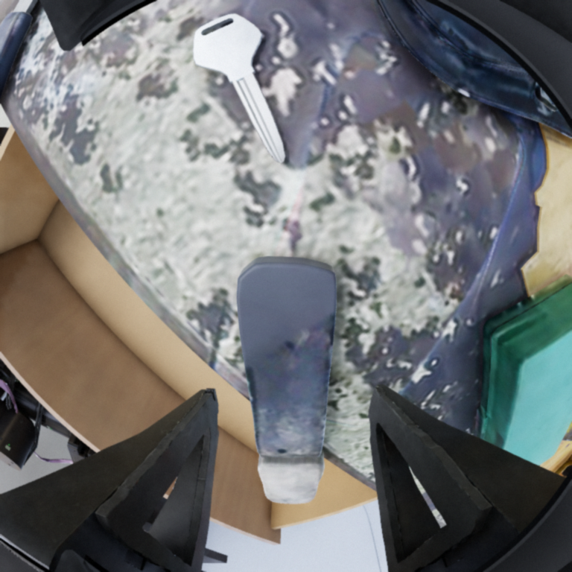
Relative to the gripper's current aim, how far over and up or down is the silver key at [213, 51] in mm?
28 millimeters left and 121 millimeters up to line up with the silver key at [213, 51].

How far forward must the end effector still travel before its fingertips draw level with the silver key at [213, 51] in mm?
Approximately 26 millimeters.

Right or left: which way to slide the gripper toward the spot at pixel [535, 283]?
I'm going with right.

Is the spot at pixel [385, 153] within 40 millimeters of the gripper's line of approach?
no

I'd like to know the vertical offset, gripper frame, from my fingers' line to the spot at pixel [201, 98]. Answer in mm.
Moving 103 millimeters up aligns it.

From the wrist camera's point of view, how high or low is the spot at pixel [535, 283] relative to the gripper's aim in mm?
Estimate: 36 millimeters up.

